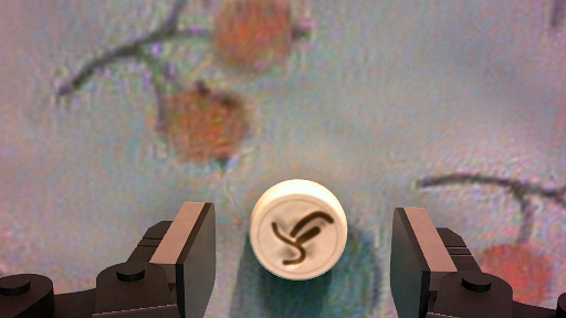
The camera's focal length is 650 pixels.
Measured from the camera, the spot at pixel (x=321, y=218) is 160 mm away.
The camera depth at the spot at pixel (x=122, y=275) is 112 mm.
The spot at pixel (x=493, y=261) sits 172 mm from the camera.
The spot at pixel (x=564, y=101) has a depth from the camera of 159 mm.
